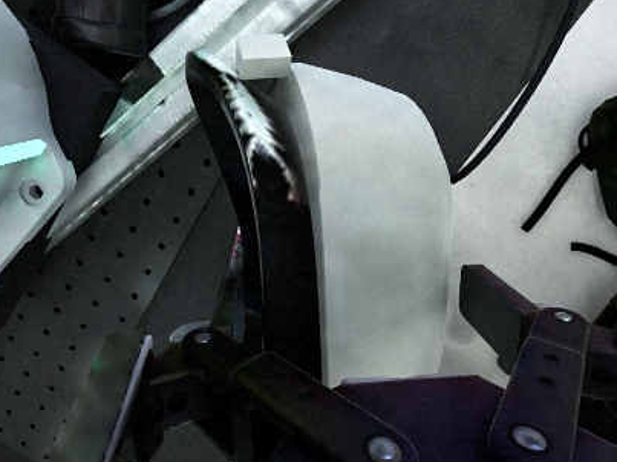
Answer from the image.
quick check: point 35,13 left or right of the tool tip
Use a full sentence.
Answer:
To grasp point 35,13, the jaws have to slide left.
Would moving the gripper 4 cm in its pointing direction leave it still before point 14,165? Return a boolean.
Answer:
True
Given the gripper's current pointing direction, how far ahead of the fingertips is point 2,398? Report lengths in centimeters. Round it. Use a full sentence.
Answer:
The fingertips would draw even with point 2,398 after a forward move of 15 cm.
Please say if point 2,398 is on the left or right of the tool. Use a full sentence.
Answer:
To grasp point 2,398, the jaws have to slide left.
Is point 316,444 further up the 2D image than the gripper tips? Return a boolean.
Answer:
False.
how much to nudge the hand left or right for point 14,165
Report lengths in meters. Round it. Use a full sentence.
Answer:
The left/right gap between the gripper fingers and point 14,165 measures 0.17 m to the left.
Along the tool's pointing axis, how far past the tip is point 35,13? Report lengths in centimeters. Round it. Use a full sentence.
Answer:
The along-axis distance from the fingertips to point 35,13 works out to 15 cm.
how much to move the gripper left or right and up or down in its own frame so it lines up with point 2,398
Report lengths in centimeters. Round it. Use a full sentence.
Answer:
The sideways and vertical offset from the gripper's axis to point 2,398 is 28 cm to the left and 19 cm down.
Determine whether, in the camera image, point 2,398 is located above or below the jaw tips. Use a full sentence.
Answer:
Point 2,398 appears below the jaw tips in the camera image.
